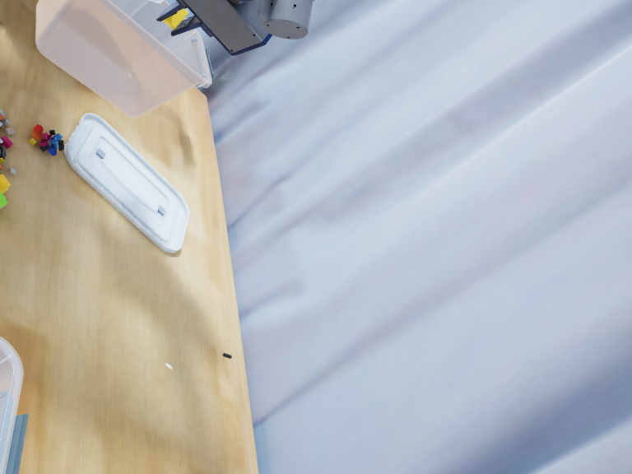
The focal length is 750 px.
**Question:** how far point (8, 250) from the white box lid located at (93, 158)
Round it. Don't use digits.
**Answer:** Thirty-one centimetres

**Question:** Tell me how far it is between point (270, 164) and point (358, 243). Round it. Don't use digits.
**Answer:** Thirty-four centimetres

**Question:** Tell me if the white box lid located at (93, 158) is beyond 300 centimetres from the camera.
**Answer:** Nope

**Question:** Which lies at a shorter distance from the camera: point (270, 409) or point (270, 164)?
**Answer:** Point (270, 409)

